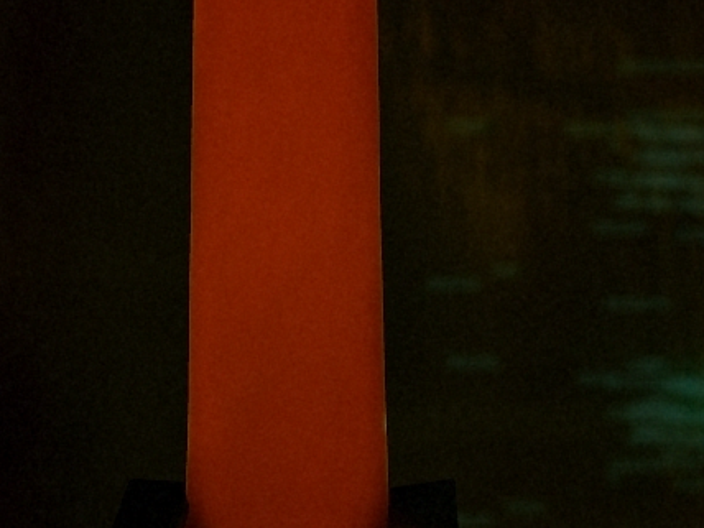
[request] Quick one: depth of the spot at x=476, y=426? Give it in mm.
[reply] 257 mm
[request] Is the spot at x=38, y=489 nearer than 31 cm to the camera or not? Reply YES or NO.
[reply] YES
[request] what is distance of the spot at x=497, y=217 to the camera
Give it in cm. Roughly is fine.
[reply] 26 cm
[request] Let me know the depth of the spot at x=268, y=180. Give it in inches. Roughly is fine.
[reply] 5 in
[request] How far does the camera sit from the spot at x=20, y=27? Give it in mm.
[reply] 221 mm
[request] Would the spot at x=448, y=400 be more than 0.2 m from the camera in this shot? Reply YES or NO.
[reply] YES
